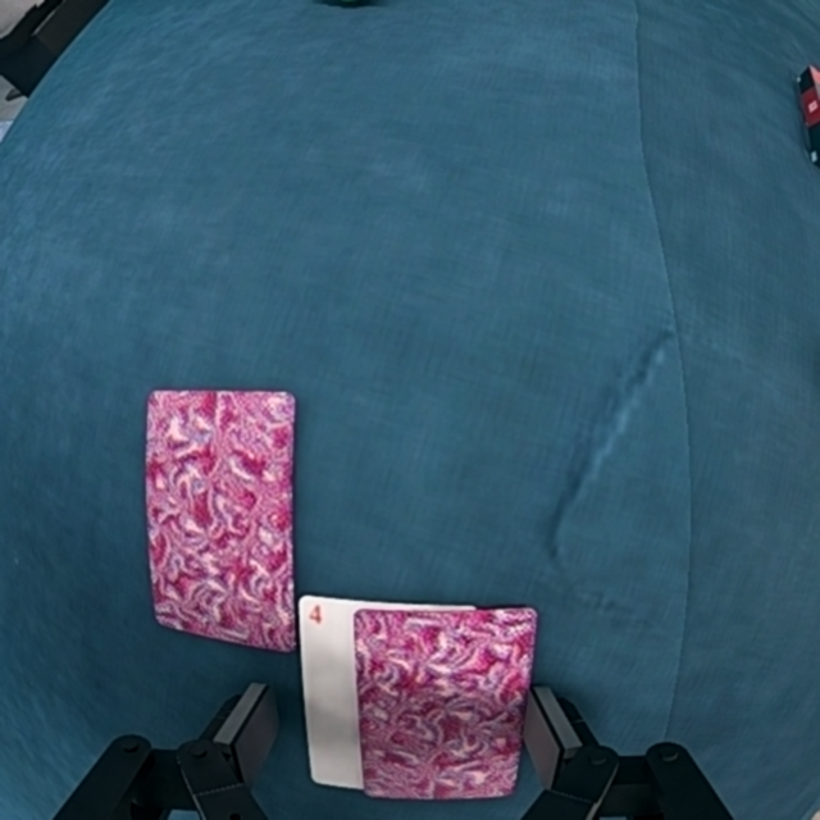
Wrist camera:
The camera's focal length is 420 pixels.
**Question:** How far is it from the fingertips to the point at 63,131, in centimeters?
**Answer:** 33.4 cm

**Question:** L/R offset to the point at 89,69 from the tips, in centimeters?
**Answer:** left 20.7 cm

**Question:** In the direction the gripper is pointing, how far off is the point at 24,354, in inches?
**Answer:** 0.2 in

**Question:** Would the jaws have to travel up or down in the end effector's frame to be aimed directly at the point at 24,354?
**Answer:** up

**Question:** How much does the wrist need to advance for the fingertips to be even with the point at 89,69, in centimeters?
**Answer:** 0.6 cm

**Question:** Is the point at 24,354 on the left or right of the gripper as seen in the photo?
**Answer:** left

